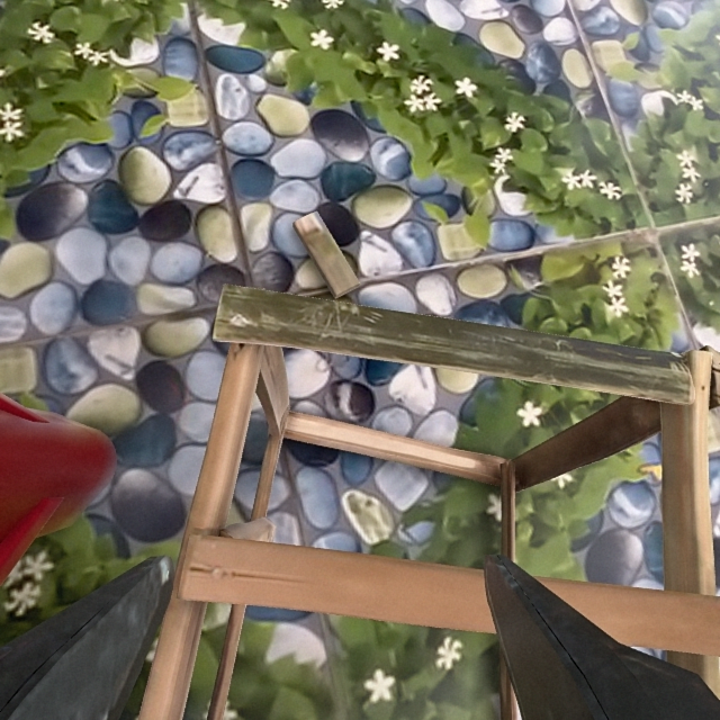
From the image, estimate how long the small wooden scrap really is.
8.0 centimeters.

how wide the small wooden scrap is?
Around 2.6 centimeters, I'd say.

